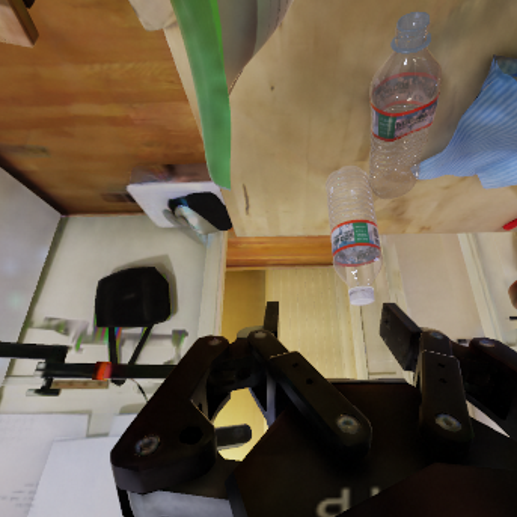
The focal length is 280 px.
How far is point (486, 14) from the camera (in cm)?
24.8
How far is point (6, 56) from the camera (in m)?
1.068
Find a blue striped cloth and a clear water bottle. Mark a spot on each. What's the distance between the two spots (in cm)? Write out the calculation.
Blue striped cloth: pixel (499, 156), depth ≈ 37.0 cm
Clear water bottle: pixel (342, 189), depth ≈ 39.0 cm
Difference across the image ≈ 20.4 cm
Depth difference = 39.0 − 37.0 = 2.0 cm
Distance = √(difference across the image² + depth difference²) = √(20.4² + 2.0²) = 20.5 cm
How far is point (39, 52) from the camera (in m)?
1.057
